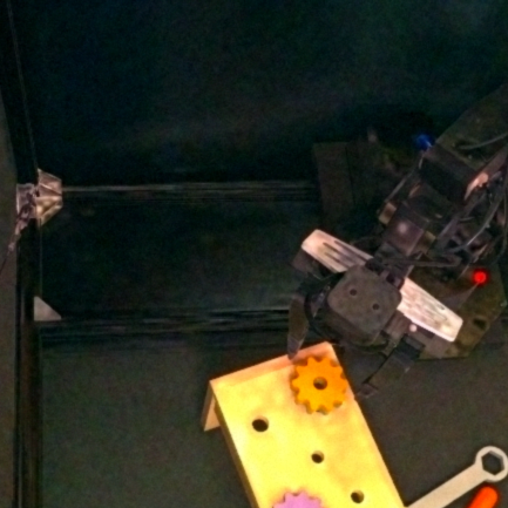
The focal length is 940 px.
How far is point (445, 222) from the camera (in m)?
0.74
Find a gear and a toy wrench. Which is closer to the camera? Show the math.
Gear: at (325, 399), depth ≈ 87.2 cm
Toy wrench: at (434, 505), depth ≈ 98.1 cm
Comparison: 87.2 < 98.1
Answer: gear
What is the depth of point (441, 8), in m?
0.97
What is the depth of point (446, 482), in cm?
99.3
